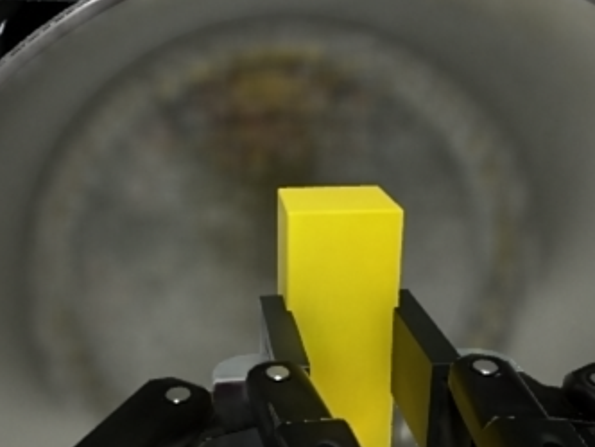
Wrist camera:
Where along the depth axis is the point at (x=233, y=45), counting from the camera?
204 millimeters
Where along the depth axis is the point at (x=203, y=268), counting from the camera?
226 millimeters
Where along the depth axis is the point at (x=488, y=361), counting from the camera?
130 millimeters
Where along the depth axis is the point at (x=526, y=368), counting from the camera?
230 millimeters
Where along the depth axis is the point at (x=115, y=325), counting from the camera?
227 millimeters
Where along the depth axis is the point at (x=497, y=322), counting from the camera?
242 millimeters
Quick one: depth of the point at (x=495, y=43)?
169 millimeters
